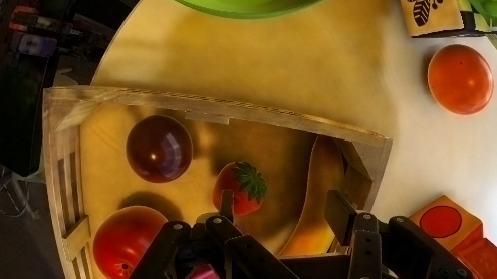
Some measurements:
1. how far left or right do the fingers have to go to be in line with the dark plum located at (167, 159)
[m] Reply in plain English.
The lateral move that lines the hand up with the dark plum located at (167, 159) is 0.079m left.
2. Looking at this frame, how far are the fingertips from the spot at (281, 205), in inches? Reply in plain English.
The gap from the gripper tips to the spot at (281, 205) is around 2.9in.
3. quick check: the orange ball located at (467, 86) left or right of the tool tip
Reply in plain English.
Measured against the claw, the orange ball located at (467, 86) lies right.
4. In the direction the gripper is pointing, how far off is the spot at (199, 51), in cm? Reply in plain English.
Depth-wise, along the approach, the spot at (199, 51) lies in front of the fingers by 7.1cm.
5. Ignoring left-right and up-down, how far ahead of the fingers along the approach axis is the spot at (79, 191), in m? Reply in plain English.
The gripper's remaining advance to be level with the spot at (79, 191) is 0.056m.
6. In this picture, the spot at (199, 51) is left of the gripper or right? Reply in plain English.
With respect to the fingers, the spot at (199, 51) is located on the left.
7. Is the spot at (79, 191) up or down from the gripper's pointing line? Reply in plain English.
In the gripper frame, the vertical direction toward the spot at (79, 191) is down.
